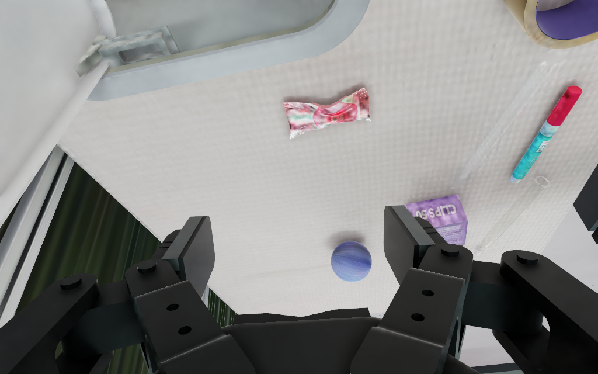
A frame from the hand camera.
**Question:** Could you estimate how far the teal marker seen at (x=534, y=151) is from the fingertips of the gripper, in centimetres? Round it. Don't use digits.
**Answer:** Forty centimetres

**Question:** Could you estimate how far the red candy packet is from the fingertips of the gripper, in centimetres? Round it. Don't use digits.
**Answer:** Twenty-four centimetres

**Question:** Could you estimate how far point (x=204, y=16) is from the fingertips of the gripper, in centimetres? Round it. Don't use digits.
**Answer:** Twelve centimetres

